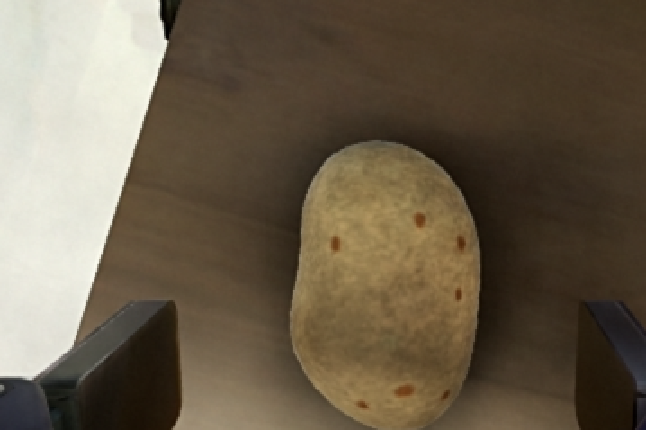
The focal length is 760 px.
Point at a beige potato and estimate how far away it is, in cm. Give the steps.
Location: (416, 279)
Opposite edges: (370, 426), (404, 146)
Size in pixels = sqrt((404 - 370)^2 + (426 - 146)^2) = 282 px
Physical size ≈ 5.7 cm
Distance = focal length * physical size / size in pixels = 760 * 5.7 / 282 = 15.4 cm
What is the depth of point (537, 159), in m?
0.182
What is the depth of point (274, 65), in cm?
18.3
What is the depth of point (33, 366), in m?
0.876
